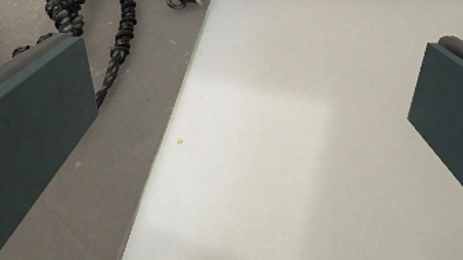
Query: Find: distance between gripper tips and the spot at pixel <61, 13>.
[a] 11.5 centimetres
[b] 17.6 centimetres
Result: b
